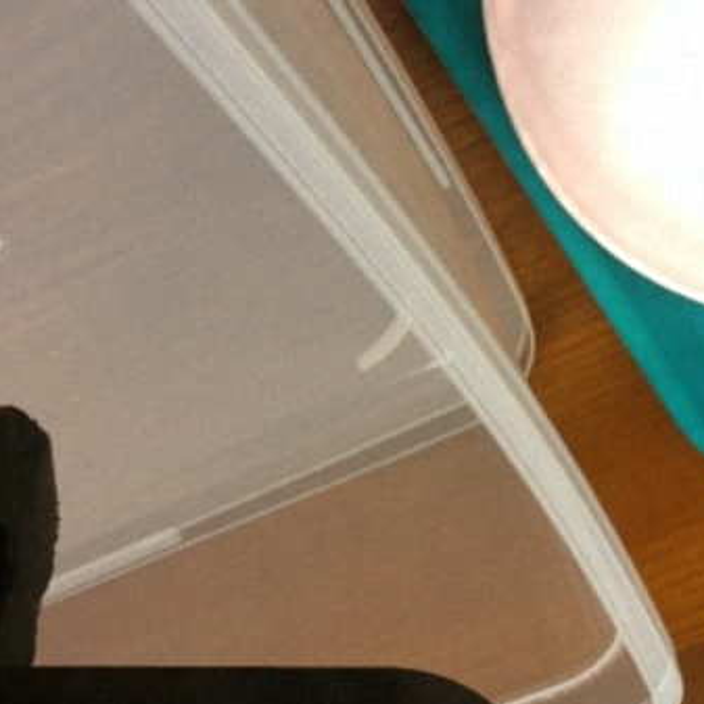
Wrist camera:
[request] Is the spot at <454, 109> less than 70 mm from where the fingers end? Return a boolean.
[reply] false
